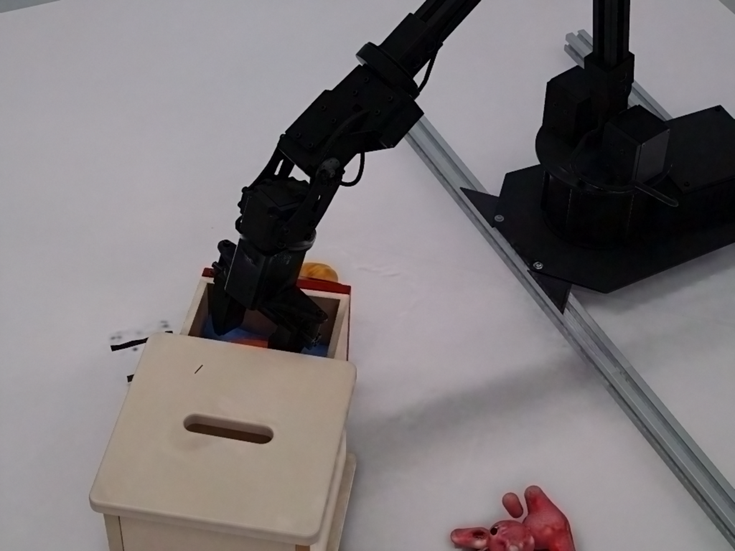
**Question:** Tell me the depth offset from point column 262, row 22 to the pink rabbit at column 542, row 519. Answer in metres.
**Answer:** -0.47

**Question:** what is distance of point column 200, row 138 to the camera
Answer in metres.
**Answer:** 1.44

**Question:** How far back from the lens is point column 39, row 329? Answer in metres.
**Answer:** 1.26

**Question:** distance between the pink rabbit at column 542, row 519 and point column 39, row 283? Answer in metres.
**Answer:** 0.47

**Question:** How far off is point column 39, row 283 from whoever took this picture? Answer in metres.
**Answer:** 1.29

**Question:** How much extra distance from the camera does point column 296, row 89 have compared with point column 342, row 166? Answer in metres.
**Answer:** 0.45

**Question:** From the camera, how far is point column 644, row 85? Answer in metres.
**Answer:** 1.51

